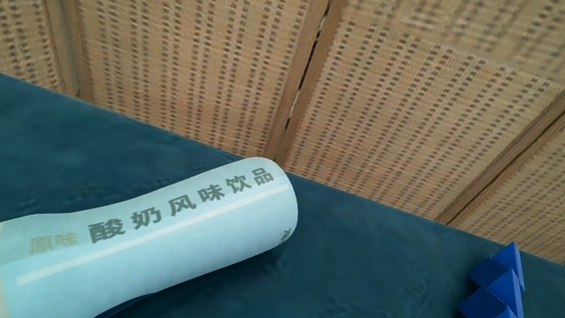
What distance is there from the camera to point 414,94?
54.3cm

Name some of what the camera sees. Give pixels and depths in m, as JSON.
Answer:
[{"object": "blue snake puzzle", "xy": [507, 289], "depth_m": 0.172}]

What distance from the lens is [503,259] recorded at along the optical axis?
0.202m

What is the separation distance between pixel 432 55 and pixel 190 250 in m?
0.555

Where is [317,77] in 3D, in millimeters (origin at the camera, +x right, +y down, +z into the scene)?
(76, -178, 567)

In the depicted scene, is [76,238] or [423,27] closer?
[76,238]

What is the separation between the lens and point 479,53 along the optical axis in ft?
1.569

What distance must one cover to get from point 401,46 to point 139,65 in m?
0.554

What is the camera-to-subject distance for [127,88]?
0.615 meters

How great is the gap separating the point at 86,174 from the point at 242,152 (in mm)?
529

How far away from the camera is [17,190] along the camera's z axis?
15.9cm

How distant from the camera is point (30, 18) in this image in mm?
470

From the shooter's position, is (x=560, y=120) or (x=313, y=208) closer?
(x=313, y=208)

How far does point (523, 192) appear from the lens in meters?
0.630

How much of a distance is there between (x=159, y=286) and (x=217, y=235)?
0.033m

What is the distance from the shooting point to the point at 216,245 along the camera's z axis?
0.406 ft

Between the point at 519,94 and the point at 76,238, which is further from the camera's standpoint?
the point at 519,94

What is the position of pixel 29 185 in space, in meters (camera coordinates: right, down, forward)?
(-0.160, 0.016, 0.164)
